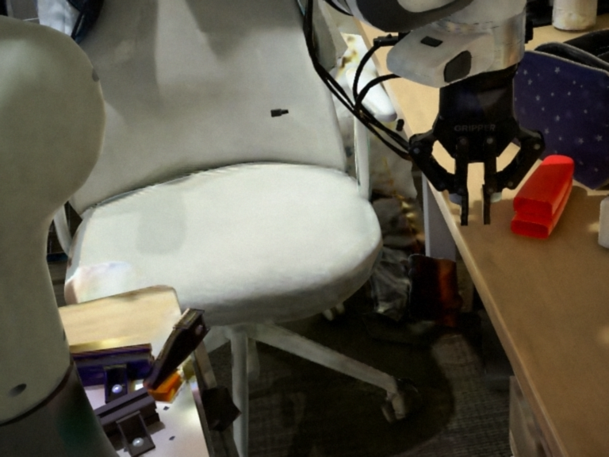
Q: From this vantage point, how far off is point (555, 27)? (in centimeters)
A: Maybe 142 cm.
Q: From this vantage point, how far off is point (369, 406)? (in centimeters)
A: Maybe 184 cm.
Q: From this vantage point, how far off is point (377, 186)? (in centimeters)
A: Maybe 243 cm.
